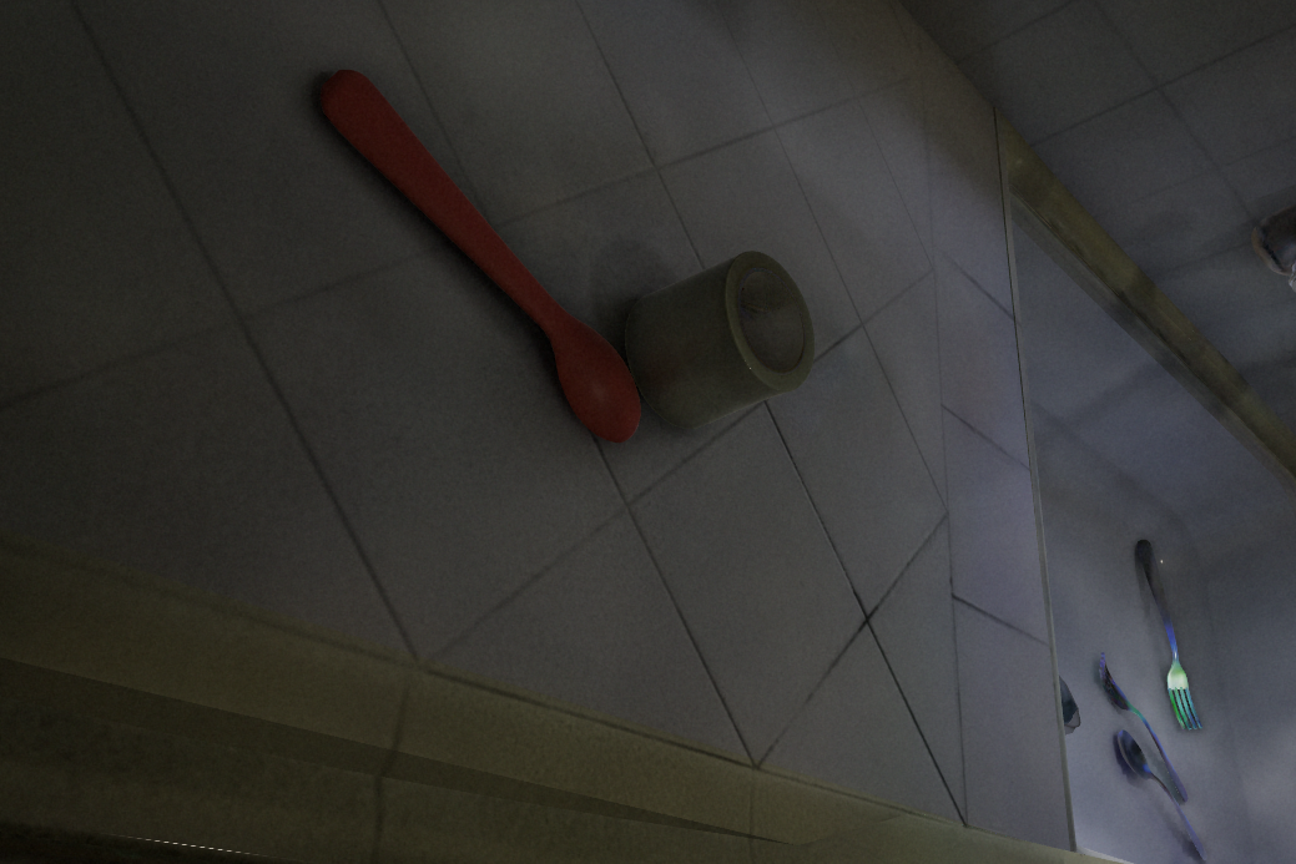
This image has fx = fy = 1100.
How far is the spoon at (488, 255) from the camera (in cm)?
36.5
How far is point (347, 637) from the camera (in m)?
0.296
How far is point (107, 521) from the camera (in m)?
0.259
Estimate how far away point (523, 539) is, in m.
0.351
